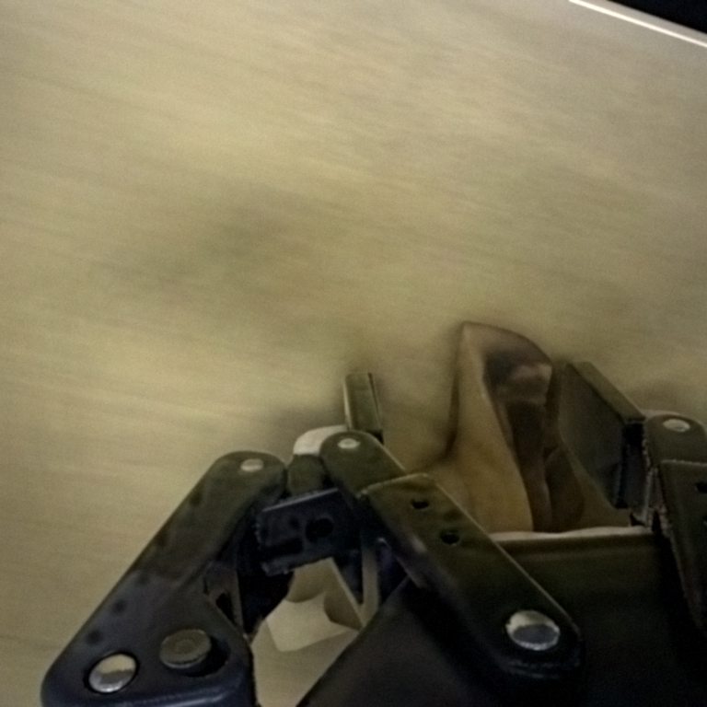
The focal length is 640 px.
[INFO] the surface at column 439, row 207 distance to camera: 5.9 inches.
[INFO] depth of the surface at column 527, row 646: 2.7 inches.
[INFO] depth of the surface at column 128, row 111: 5.4 inches.
